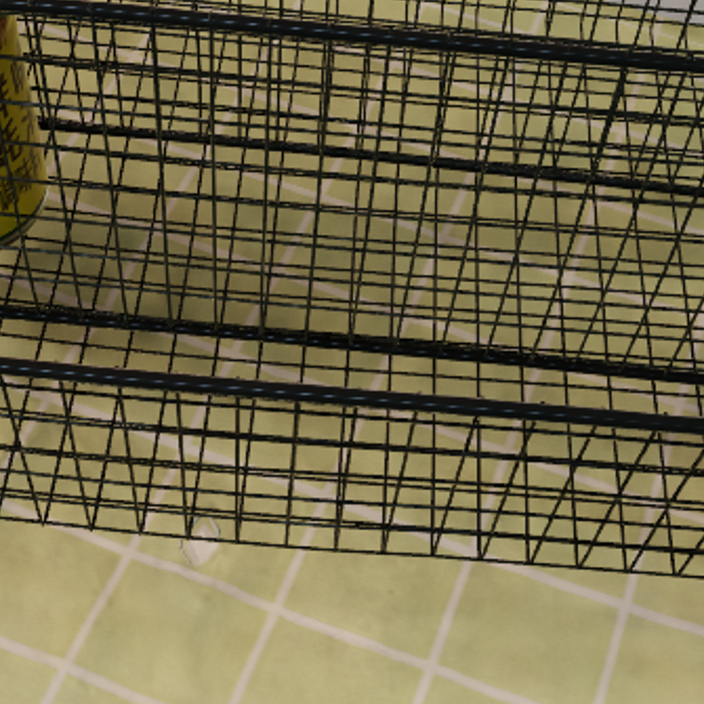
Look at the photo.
Could you figure out which of the surface at x=358, y=688 and the surface at x=219, y=101 is farther away? Answer: The surface at x=219, y=101
How far into the scene is the surface at x=553, y=604, counting from the camera? Round it. Answer: 36 centimeters
Need depth of the surface at x=572, y=696 from the camera. Round it. Answer: 34 centimeters
